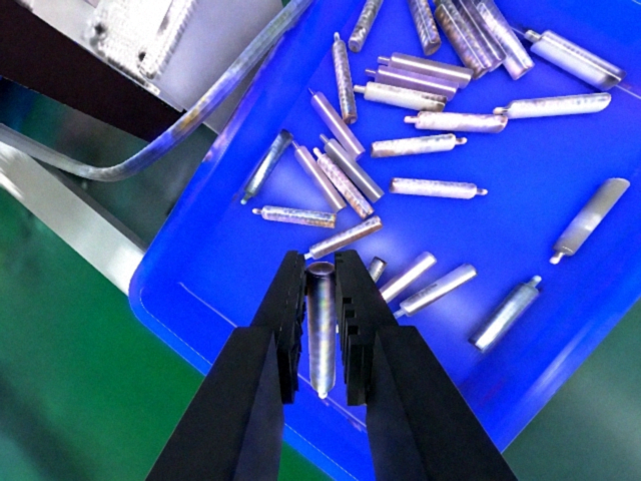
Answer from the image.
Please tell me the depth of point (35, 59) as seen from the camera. around 0.098 m
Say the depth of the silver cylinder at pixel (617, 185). around 0.127 m
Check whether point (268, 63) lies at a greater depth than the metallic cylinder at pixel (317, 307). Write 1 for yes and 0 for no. 1
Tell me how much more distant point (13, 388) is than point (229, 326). around 0.049 m
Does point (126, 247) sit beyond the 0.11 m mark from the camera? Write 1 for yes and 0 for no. 1
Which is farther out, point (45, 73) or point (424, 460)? point (45, 73)
